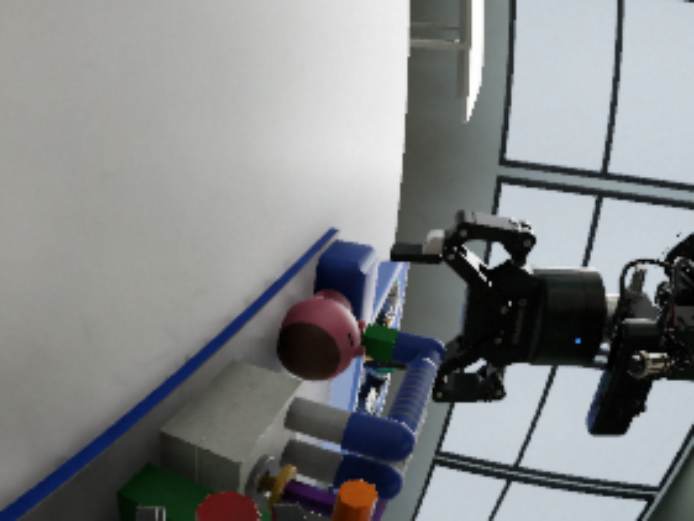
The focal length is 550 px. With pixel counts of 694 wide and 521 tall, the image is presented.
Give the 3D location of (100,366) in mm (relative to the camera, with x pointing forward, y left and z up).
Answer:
(198, 94, -45)

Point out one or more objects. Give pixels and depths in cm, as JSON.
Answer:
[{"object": "orange hexagonal rod", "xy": [361, 492], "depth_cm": 18.3}]

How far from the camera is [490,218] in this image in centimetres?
39.4

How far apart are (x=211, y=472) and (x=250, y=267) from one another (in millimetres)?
126

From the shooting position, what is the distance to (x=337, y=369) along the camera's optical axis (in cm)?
35.7

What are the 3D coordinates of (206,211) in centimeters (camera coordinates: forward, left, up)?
(25.3, 6.6, 2.3)

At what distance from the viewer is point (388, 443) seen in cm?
25.7

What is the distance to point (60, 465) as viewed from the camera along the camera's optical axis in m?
0.186

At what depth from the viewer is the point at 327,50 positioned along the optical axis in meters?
0.377

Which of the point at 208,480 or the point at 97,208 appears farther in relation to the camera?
the point at 208,480

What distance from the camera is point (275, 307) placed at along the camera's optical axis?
0.343 meters

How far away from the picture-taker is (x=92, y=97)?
0.527 ft

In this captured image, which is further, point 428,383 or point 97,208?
point 428,383

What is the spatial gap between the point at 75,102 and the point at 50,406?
110mm

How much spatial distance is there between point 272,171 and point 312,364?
4.90 inches

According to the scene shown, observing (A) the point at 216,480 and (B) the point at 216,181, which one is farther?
(B) the point at 216,181

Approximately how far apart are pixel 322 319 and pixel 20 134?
24.2cm

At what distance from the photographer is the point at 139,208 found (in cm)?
20.1
